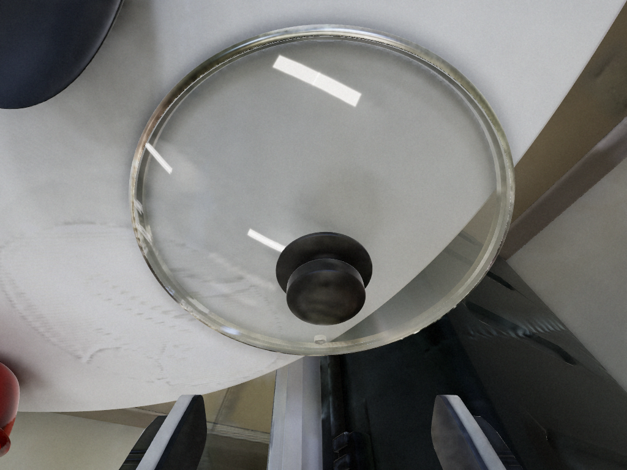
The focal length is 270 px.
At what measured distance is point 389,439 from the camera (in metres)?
0.398

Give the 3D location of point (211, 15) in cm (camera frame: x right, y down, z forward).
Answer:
(-4.7, -10.1, 12.6)

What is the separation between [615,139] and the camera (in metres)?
0.854

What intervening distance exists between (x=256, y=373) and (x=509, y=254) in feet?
3.563

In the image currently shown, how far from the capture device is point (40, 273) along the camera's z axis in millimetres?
210

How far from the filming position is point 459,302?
217 millimetres

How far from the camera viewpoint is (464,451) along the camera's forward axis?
0.076 metres

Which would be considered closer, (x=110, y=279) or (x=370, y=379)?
(x=110, y=279)

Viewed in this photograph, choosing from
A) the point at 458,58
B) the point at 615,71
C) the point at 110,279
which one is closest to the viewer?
the point at 458,58

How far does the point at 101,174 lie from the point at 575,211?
3.967 ft

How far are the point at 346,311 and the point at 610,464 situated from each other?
1.752 feet

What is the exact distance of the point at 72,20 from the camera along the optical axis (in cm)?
11.2

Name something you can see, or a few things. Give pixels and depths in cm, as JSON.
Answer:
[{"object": "glass pot lid", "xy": [379, 216], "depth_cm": 15.2}]

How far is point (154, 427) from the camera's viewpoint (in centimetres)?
8.3

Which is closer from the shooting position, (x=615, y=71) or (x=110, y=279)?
(x=110, y=279)

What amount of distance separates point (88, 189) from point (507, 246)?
124.5 cm

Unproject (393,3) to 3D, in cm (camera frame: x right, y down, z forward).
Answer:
(3.6, -10.5, 12.4)

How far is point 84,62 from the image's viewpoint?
0.106 m
